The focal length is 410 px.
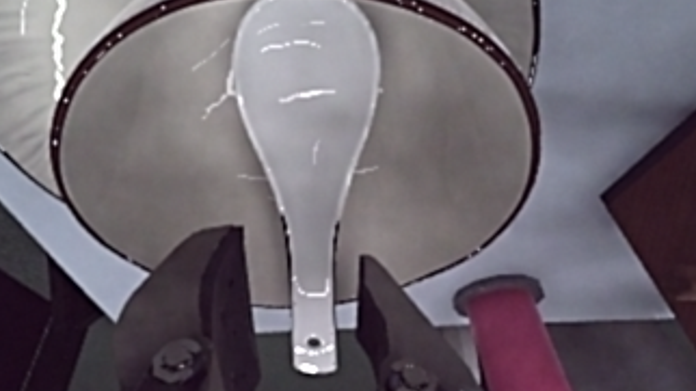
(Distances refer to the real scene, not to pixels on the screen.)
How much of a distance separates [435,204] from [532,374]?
0.179 meters

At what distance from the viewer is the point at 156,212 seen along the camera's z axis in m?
0.127

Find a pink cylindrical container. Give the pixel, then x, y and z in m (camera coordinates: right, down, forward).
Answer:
(506, 312), at (0.101, 0.077, 0.288)

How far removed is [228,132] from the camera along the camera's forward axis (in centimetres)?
14.4

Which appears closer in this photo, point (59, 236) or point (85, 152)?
point (85, 152)

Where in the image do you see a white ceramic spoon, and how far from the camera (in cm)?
(320, 72), 12.6 cm

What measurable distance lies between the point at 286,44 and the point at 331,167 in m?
0.040

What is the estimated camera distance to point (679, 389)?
0.427 metres

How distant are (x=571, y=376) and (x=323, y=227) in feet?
1.320

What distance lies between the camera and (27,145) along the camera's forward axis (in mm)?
135

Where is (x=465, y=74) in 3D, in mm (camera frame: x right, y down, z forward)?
(30, -33, 115)

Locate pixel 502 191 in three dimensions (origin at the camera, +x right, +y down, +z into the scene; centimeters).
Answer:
(3.9, -0.1, 11.4)

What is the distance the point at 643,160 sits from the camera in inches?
8.32

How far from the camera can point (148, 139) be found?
0.122 metres

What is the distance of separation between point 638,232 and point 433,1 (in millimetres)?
194

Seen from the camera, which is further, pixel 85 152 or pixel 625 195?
pixel 625 195

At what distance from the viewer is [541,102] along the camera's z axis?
18.1 centimetres

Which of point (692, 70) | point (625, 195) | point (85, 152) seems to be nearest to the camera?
point (85, 152)

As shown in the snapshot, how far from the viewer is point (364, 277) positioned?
110 millimetres
